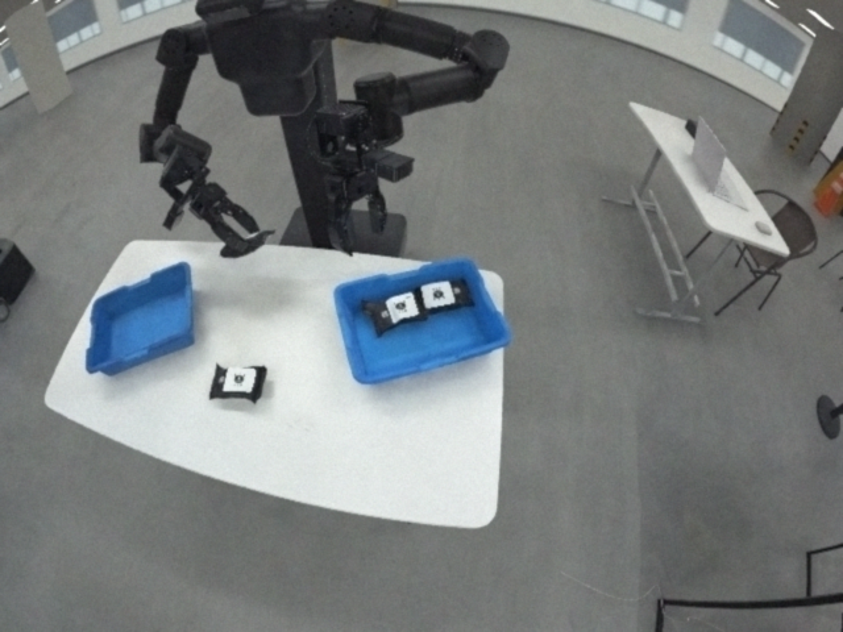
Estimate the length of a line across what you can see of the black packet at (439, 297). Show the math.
Actual size ~ 11.3 cm
Edges: (421, 301), (469, 291)
Size in the image = sqrt((469 - 421)**2 + (301 - 291)**2) = 49 px
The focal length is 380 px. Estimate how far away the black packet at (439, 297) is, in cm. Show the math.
Depth = focal length * actual size / size in the image = 380 * 11.3 / 49 = 87.6 cm
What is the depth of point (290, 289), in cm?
87.5
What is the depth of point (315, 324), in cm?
82.1
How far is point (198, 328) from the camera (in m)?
0.799
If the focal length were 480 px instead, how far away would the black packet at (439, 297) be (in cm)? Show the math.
Depth = focal length * actual size / size in the image = 480 * 11.3 / 49 = 110.7 cm
